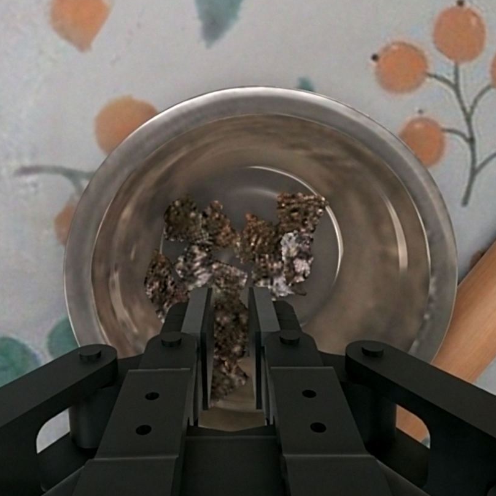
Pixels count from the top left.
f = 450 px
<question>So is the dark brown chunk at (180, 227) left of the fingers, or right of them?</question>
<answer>My answer: left.</answer>
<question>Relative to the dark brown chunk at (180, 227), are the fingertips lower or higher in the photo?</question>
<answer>The fingertips are lower in the photo.</answer>
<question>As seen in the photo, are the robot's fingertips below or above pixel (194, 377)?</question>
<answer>The robot's fingertips appear above pixel (194, 377) in the photo.</answer>
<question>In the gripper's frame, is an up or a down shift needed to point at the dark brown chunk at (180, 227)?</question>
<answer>In the gripper frame, the vertical direction toward the dark brown chunk at (180, 227) is up.</answer>
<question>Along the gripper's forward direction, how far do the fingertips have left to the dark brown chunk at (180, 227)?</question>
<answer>The dark brown chunk at (180, 227) is 0.045 meters ahead.</answer>
